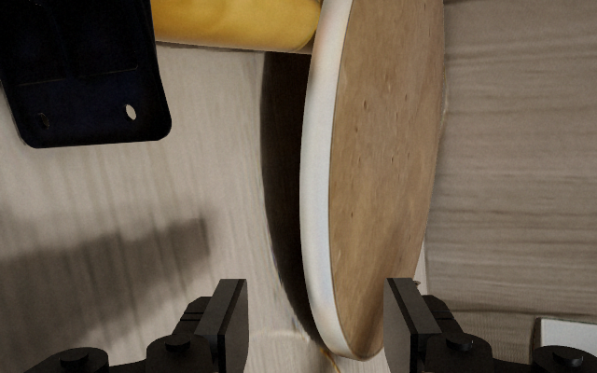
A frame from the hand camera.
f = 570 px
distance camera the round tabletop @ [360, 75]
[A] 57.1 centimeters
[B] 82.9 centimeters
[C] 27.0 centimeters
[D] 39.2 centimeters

C

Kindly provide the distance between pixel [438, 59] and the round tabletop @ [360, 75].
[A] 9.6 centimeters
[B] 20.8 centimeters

B

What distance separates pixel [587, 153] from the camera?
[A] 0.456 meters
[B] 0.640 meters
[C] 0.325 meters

A

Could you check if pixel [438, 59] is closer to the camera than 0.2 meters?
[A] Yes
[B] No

B

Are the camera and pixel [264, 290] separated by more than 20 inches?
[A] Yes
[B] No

B

